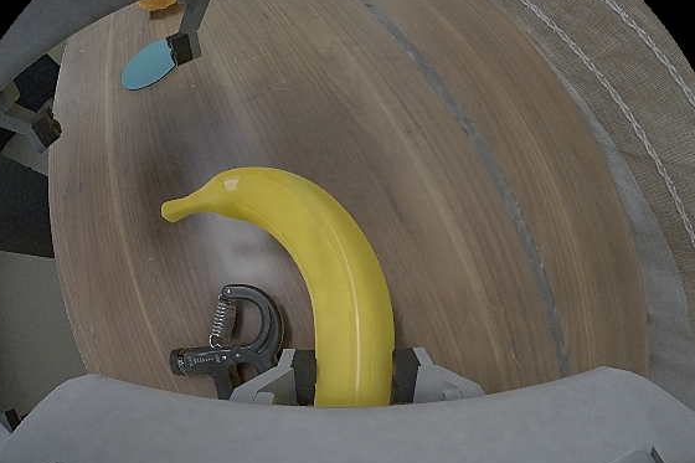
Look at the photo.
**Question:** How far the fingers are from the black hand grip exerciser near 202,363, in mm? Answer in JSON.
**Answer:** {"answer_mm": 137}

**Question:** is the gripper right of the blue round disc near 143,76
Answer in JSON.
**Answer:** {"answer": true}

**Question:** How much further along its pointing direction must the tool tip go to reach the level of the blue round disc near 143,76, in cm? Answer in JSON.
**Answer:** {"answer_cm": 16.2}

